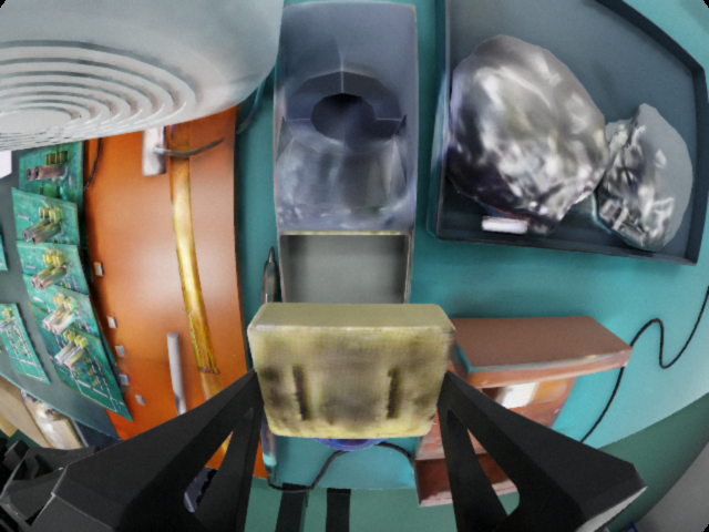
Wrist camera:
**am i right that the yellow sponge at x=320, y=364 is further from camera than the green circuit board at x=31, y=264
Write 1 for yes and 0 for no.**
0

**Tell me the distance from the viewpoint to the spot at pixel x=86, y=402.**
The z-distance from the camera to the spot at pixel x=86, y=402 is 250 millimetres.

**What's the distance to the spot at pixel x=325, y=177 from the camera position?**
Looking through the camera, the spot at pixel x=325, y=177 is about 135 millimetres away.

**From the camera, how far is the spot at pixel x=296, y=92?**
The image puts the spot at pixel x=296, y=92 at a depth of 96 millimetres.

**What's the distance to the spot at pixel x=94, y=367 from the camera position?**
The depth of the spot at pixel x=94, y=367 is 208 millimetres.

**Who's farther from the camera here, the spot at pixel x=218, y=386 or the spot at pixel x=600, y=135?**
Comparing how far the spot at pixel x=218, y=386 and the spot at pixel x=600, y=135 are from the camera, the farther is the spot at pixel x=218, y=386.

**What's the depth to the spot at pixel x=98, y=251?**
Measured from the camera, the spot at pixel x=98, y=251 is 186 millimetres away.

